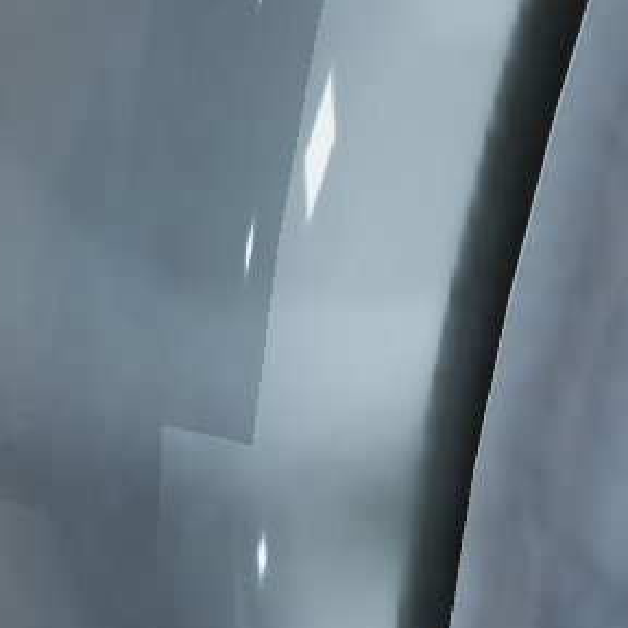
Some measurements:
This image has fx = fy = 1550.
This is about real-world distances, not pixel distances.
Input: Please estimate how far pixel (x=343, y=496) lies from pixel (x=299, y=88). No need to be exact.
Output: Around 3 centimetres, point to point.
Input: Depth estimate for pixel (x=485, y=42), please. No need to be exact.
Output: The depth is 11 centimetres.
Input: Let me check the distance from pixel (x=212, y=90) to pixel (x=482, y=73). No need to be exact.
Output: Close to 2 centimetres.
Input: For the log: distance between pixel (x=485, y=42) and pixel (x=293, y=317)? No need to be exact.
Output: Approximately 2 centimetres.
